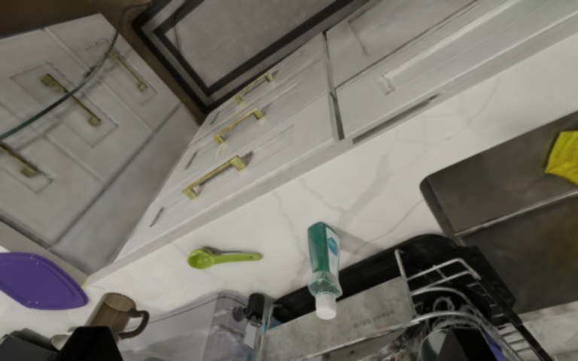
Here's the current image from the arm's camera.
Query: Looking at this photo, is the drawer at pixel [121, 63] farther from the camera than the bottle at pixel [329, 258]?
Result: Yes.
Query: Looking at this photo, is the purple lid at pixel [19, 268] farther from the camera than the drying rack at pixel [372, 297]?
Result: Yes.
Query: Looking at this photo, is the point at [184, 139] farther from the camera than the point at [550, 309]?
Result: Yes.
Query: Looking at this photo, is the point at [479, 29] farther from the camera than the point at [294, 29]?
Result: No.
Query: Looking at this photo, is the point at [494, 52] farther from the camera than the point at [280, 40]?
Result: No.
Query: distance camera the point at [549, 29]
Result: 30.4 cm.
